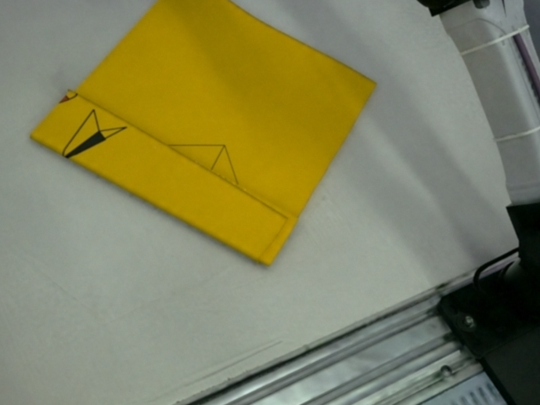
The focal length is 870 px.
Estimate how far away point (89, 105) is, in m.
0.916
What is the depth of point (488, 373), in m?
0.858
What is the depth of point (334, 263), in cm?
89.1
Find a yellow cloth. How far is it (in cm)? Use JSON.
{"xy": [180, 118], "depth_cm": 94.4}
